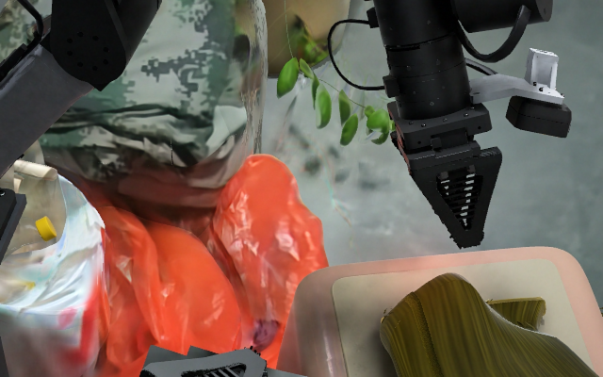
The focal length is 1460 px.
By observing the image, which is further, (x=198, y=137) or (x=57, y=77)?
(x=198, y=137)

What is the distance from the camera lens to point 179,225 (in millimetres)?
1847

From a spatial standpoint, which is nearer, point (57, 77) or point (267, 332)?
point (57, 77)

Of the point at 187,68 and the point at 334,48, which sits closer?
the point at 187,68

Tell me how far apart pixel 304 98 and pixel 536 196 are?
1.314 feet

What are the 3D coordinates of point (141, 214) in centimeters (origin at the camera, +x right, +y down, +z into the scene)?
(-19.8, 3.2, 181.1)

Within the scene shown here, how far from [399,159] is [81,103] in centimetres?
57.6

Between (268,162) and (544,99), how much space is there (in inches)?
32.29

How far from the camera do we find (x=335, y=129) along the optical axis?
219.5 cm

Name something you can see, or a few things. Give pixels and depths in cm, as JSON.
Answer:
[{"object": "yellow bottle cap", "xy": [44, 228], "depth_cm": 161.0}]

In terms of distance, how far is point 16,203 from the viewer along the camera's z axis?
4.837 feet

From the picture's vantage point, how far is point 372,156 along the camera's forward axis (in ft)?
7.04

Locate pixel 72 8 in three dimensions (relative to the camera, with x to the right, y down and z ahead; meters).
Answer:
(-0.174, -0.136, 1.110)

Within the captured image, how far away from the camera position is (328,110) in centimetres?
203.4

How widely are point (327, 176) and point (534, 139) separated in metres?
0.32

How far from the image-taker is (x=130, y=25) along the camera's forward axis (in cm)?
113.6

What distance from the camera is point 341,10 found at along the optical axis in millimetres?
2265

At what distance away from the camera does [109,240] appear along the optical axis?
1763mm
